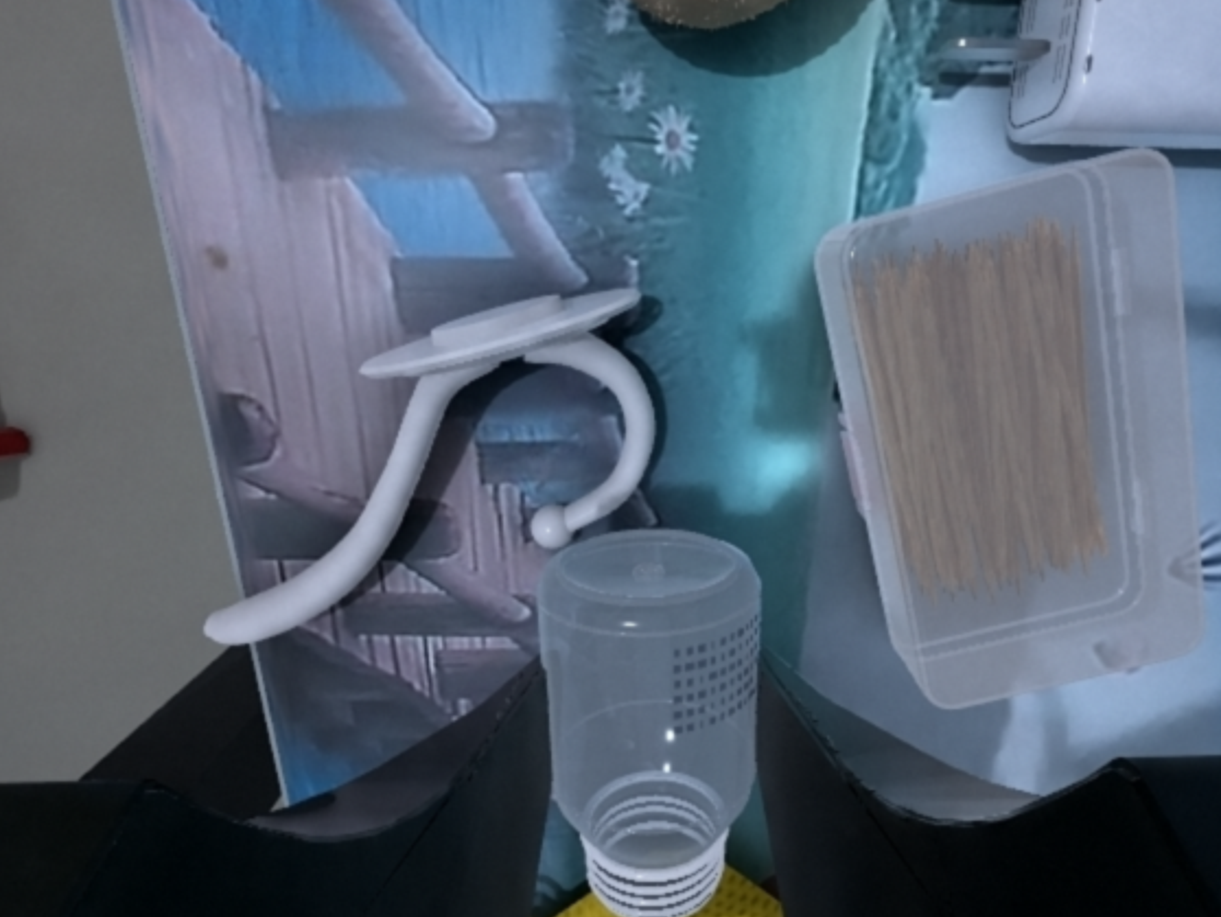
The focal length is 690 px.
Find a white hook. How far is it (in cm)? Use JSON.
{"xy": [276, 609], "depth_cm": 13.9}
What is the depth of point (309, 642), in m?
0.154
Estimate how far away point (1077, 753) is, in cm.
16.5
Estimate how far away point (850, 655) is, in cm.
15.7
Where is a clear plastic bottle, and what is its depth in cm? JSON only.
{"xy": [661, 745], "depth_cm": 11.8}
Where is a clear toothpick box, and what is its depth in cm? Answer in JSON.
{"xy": [1047, 379], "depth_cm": 11.7}
